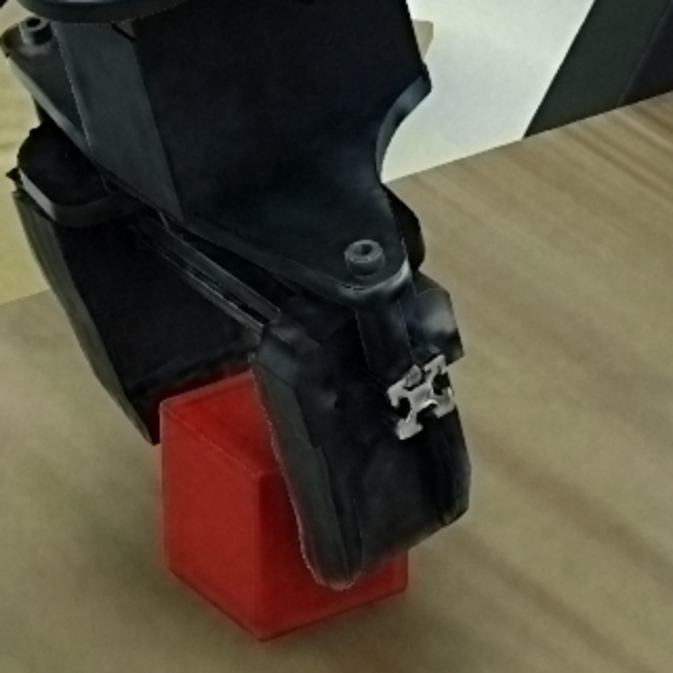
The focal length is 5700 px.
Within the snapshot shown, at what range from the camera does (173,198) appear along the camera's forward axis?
0.852 metres

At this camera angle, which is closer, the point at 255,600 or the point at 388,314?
the point at 388,314

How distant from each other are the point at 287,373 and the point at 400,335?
18mm

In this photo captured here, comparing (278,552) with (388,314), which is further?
(278,552)

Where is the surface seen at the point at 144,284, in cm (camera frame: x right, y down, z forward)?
(-3.1, -0.8, 90.5)

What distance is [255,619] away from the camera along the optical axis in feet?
2.936

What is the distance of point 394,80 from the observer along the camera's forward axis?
0.865 meters

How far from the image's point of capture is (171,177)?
0.849 metres

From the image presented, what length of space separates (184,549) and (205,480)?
1.7 cm

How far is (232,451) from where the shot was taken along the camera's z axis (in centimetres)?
88.8

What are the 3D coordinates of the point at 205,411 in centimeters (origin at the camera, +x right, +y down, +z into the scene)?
(-2.1, 1.2, 89.8)

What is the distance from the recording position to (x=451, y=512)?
0.883 m

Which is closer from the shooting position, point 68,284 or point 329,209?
point 329,209

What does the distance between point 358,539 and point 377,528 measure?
0.55 inches

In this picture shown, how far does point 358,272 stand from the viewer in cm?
83.1

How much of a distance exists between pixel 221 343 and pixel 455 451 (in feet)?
0.201

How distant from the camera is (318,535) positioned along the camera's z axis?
0.874m

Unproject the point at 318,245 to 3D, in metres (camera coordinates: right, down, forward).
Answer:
(-0.003, -0.013, 0.840)

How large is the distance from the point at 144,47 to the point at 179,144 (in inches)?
0.73

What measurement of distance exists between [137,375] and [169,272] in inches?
0.70

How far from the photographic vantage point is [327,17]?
852 mm
